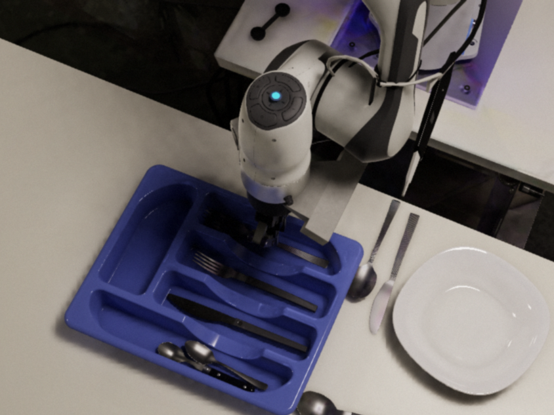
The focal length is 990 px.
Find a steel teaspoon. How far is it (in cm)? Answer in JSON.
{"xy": [199, 354], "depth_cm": 140.5}
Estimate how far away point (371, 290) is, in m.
1.460
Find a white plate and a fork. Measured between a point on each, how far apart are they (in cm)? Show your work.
White plate: pixel (482, 332), depth ≈ 144.7 cm
Fork: pixel (221, 271), depth ≈ 146.5 cm
Difference across the image ≈ 39.1 cm
Depth difference = 146.5 - 144.7 = 1.8 cm
Straight-line distance = sqrt(difference across the image^2 + depth difference^2) = sqrt(39.1^2 + 1.8^2) = 39.1 cm
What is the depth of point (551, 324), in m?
1.464
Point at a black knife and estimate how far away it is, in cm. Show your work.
Position in the image: (199, 309)
Edge pixels: (169, 298), (306, 352)
Span in the image = sqrt((306 - 169)^2 + (352 - 298)^2) = 147 px
Actual span ≈ 21.4 cm
Distance = focal length * actual span / span in the image = 990 * 21.4 / 147 = 144.1 cm
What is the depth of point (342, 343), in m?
1.431
